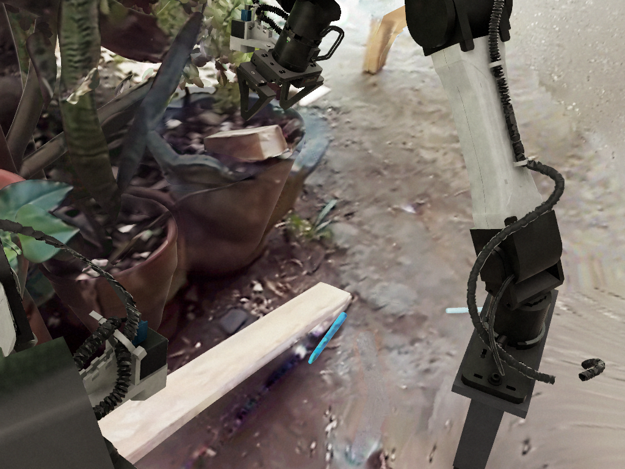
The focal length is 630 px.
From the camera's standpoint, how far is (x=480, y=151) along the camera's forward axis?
2.155 feet

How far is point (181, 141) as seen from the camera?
3.955 feet

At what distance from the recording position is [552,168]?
62.6cm

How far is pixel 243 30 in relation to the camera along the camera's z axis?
0.953 meters

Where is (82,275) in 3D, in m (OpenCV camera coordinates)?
(-0.339, 0.060, 0.929)

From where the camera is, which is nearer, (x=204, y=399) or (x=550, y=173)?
(x=550, y=173)

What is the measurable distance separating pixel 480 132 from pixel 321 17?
0.315m

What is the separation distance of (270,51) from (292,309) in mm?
415

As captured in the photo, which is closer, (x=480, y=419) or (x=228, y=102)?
(x=480, y=419)

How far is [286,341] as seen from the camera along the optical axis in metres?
0.930

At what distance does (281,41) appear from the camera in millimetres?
902

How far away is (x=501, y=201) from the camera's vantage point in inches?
25.64

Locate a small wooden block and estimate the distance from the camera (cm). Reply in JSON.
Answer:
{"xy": [224, 144], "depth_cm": 103.9}

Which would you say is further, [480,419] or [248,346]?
[248,346]

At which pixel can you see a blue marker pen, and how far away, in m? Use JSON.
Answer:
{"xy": [324, 340], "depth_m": 1.083}

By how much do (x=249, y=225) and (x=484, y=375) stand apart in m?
0.577

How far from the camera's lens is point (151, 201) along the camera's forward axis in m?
1.016

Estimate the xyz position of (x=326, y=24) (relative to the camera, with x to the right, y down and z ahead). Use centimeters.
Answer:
(2.0, -29.2, 87.7)

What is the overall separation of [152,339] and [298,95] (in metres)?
0.619
